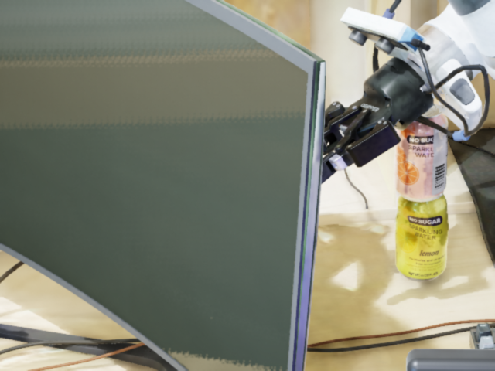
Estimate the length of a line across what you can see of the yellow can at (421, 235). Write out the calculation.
Real size: about 6.9 cm
Edge pixels: (395, 236), (447, 235)
Size in pixels = sqrt((447 - 395)^2 + (236 - 235)^2) = 52 px
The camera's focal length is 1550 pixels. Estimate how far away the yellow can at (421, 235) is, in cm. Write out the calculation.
Depth = focal length * real size / size in pixels = 1550 * 6.9 / 52 = 205.7 cm
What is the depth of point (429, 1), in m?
2.343
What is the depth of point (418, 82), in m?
1.789
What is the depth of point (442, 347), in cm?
188.7
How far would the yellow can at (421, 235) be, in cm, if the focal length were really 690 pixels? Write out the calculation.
Depth = focal length * real size / size in pixels = 690 * 6.9 / 52 = 91.6 cm
